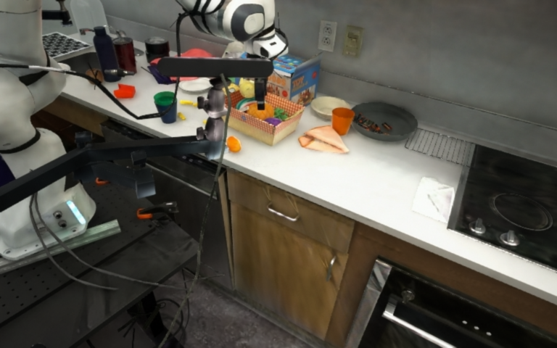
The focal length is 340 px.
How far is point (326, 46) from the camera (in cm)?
138.7
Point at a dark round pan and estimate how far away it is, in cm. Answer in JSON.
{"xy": [378, 113], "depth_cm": 137.1}
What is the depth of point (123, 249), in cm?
85.0
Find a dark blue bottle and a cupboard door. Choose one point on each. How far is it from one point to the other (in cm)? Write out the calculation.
Dark blue bottle: pixel (108, 48), depth ≈ 141.3 cm
Cupboard door: pixel (304, 273), depth ≈ 123.0 cm
Gap across the image ≈ 119.7 cm
Depth gap = 141.3 - 123.0 = 18.3 cm
Total distance = √(gap across the image² + depth gap²) = √(119.7² + 18.3²) = 121.1 cm
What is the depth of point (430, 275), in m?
0.933
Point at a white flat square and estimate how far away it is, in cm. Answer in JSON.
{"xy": [439, 204], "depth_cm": 95.5}
